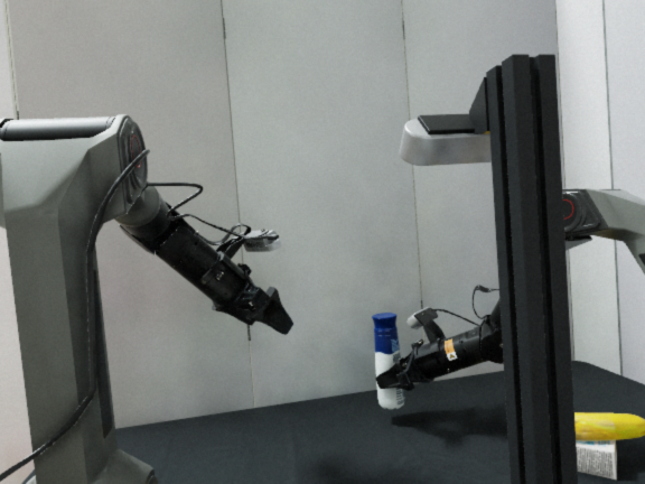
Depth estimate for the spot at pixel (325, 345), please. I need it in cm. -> 98.5 cm.
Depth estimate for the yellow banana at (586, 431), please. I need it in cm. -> 62.1 cm.
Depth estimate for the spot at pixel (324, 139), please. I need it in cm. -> 97.4 cm.
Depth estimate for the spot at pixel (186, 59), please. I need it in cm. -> 91.9 cm.
